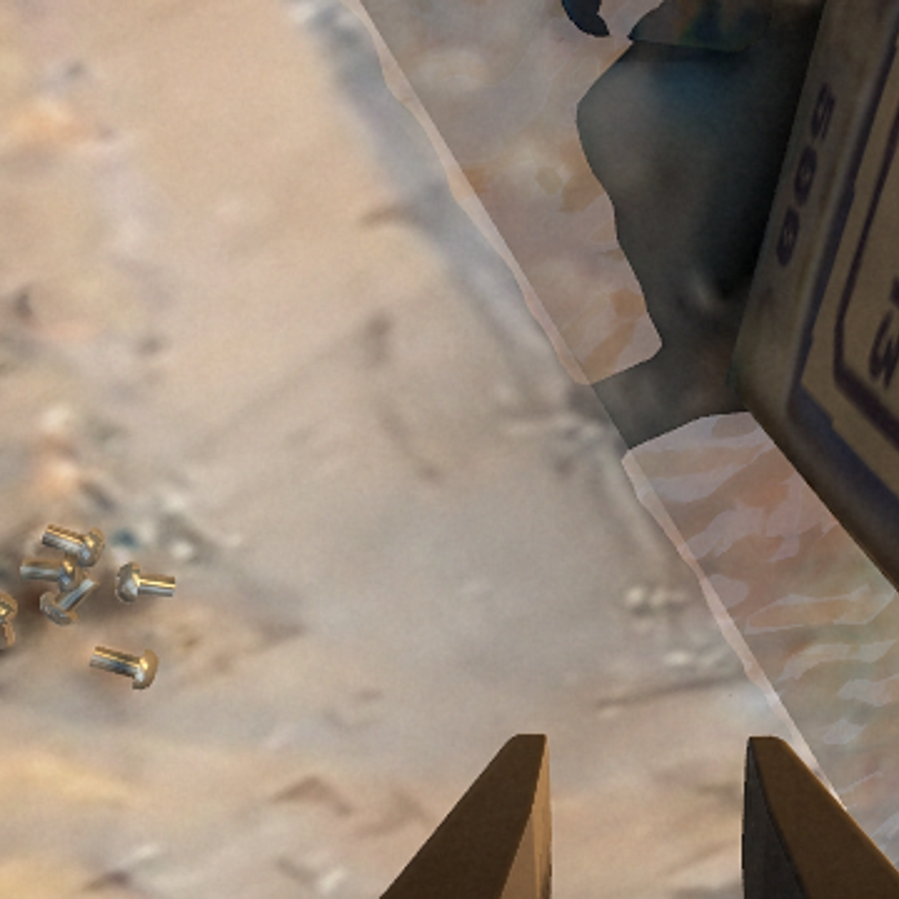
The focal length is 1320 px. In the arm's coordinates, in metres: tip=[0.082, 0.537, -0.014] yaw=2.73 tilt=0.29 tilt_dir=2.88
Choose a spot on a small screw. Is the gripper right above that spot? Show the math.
Small screw: at (146, 665)
Spot straight below the gripper: (496, 468)
Gap right in the image: about -0.047 m
Gap up in the image: about -0.017 m
Image right, in the arm's axes = (cos(yaw), sin(yaw)) = (cos(2.73), sin(2.73)) = (-0.916, 0.400)
Image up, in the arm's axes = (-sin(yaw), cos(yaw)) = (-0.400, -0.916)
Move = gap right * image right + gap up * image up = -0.047 * (-0.916, 0.400) + (-0.017) * (-0.400, -0.916) = (0.050, -0.003) m
New position = tip + move = (0.082, 0.537) + (0.050, -0.003) = (0.132, 0.534) m
Distance to move = sqrt(0.050^2 + (-0.003)^2) = 0.050 m
Lined up (within 0.02 m)? 0.050 >= 0.02, so no
